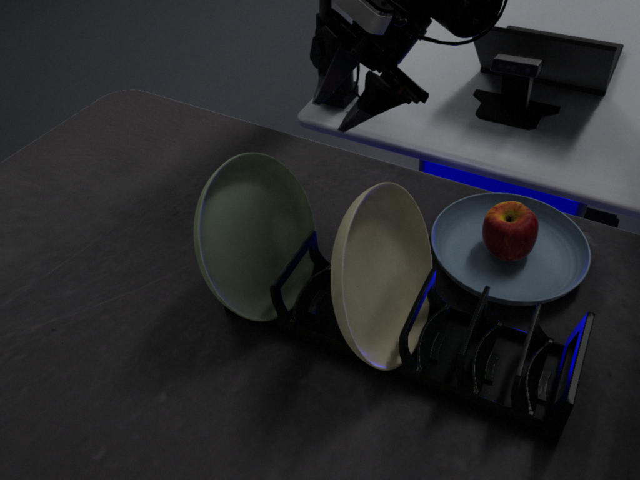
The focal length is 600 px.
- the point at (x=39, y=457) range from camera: 23.9 inches
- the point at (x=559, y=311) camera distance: 28.0 inches
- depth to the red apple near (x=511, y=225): 28.6 inches
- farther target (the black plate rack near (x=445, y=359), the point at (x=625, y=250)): the point at (x=625, y=250)
